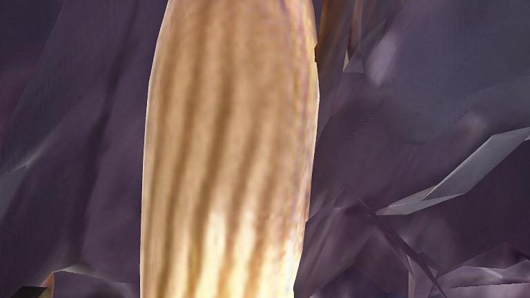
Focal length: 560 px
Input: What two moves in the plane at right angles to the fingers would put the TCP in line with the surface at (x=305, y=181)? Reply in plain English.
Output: Just 2.4 cm to the right and 3.6 cm up.
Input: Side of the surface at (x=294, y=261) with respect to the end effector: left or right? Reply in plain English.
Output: It's right for the surface at (x=294, y=261).
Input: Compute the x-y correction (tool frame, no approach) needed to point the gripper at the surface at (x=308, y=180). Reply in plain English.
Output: 2.6 cm to the right and 3.6 cm up, then it's aligned.
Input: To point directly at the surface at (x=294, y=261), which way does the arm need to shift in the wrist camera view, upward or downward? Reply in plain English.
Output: Nudge it up.
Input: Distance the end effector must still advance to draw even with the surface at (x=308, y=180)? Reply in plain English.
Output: Approx. 0.8 cm.
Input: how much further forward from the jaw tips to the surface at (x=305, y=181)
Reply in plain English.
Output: Approximately 0.5 cm.
